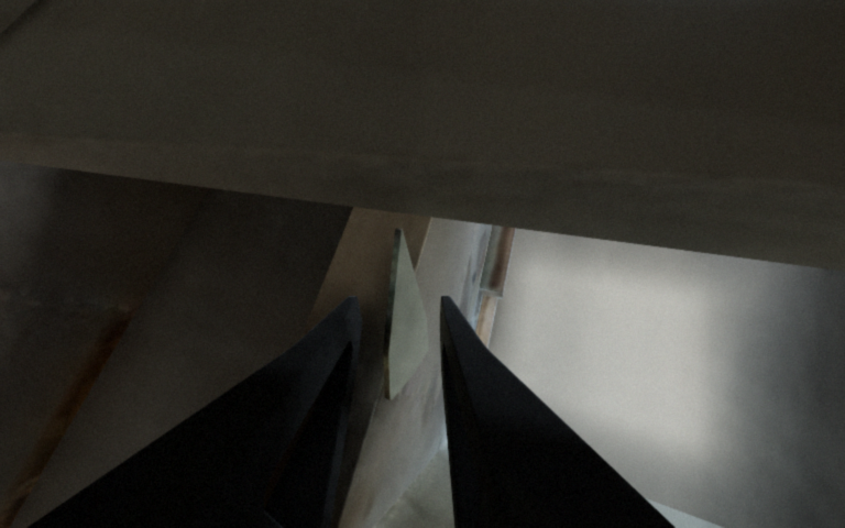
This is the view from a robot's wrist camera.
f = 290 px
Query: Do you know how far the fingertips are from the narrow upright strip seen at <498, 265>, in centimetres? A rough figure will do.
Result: approx 22 cm
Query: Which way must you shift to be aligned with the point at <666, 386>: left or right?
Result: Right.
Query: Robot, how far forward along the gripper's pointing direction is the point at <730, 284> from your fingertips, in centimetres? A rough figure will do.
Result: 19 cm along the approach axis.
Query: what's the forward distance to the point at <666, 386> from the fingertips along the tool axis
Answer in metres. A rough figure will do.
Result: 0.10 m along the approach axis.
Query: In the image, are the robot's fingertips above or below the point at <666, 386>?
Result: In the image, the robot's fingertips are above the point at <666, 386>.
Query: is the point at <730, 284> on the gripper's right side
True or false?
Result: true
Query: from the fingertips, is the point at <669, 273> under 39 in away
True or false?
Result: true
